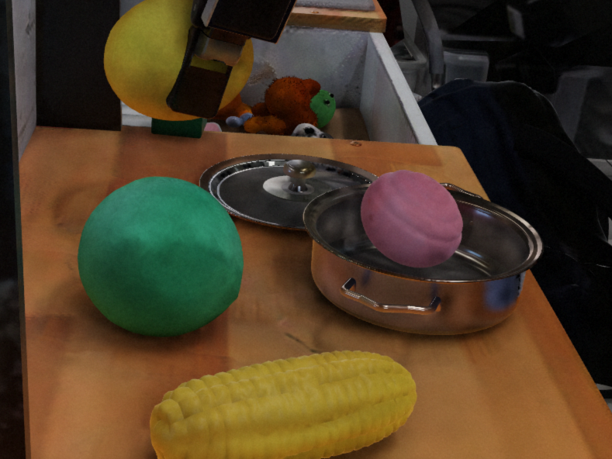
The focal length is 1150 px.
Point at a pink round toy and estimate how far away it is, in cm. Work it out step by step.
Position in the image: (396, 215)
Opposite edges: (374, 181), (450, 257)
Span in pixels = sqrt((450 - 374)**2 + (257 - 181)**2) = 107 px
Actual span ~ 4.4 cm
Depth = focal length * actual span / span in pixels = 1150 * 4.4 / 107 = 47.3 cm
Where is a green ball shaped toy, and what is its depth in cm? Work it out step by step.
Position in the image: (158, 229)
Opposite edges: (86, 294), (232, 221)
Span in pixels = sqrt((232 - 86)**2 + (294 - 221)**2) = 163 px
Actual span ~ 6.1 cm
Depth = focal length * actual span / span in pixels = 1150 * 6.1 / 163 = 43.0 cm
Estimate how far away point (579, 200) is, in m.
1.605
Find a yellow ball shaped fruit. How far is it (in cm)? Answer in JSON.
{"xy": [160, 23], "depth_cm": 48.8}
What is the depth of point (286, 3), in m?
0.452
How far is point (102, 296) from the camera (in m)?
0.427
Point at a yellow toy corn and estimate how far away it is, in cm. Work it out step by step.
Position in the image: (285, 416)
Opposite edges: (150, 431), (415, 391)
Span in pixels = sqrt((415 - 150)**2 + (431 - 391)**2) = 268 px
Actual span ~ 8.9 cm
Depth = focal length * actual span / span in pixels = 1150 * 8.9 / 268 = 38.2 cm
